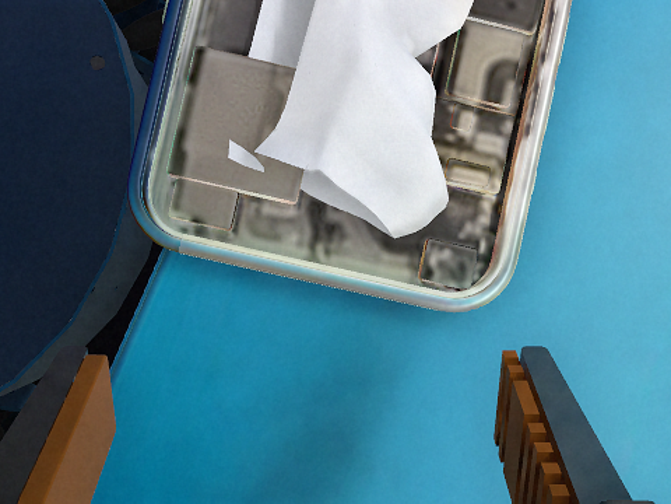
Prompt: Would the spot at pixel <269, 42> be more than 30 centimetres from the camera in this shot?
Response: no

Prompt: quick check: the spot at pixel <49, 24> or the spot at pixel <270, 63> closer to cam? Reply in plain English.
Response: Between the spot at pixel <49, 24> and the spot at pixel <270, 63>, the lens is nearest to the spot at pixel <270, 63>.

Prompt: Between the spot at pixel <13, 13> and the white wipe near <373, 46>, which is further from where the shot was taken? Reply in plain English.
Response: Between the white wipe near <373, 46> and the spot at pixel <13, 13>, the one lying at greater depth is the spot at pixel <13, 13>.

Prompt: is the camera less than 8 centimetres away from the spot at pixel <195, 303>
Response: no

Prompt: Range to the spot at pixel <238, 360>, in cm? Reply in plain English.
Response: Seen from the camera, the spot at pixel <238, 360> lies at a depth of 16.7 centimetres.

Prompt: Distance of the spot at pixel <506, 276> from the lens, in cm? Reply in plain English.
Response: The spot at pixel <506, 276> is at a depth of 16.3 centimetres.

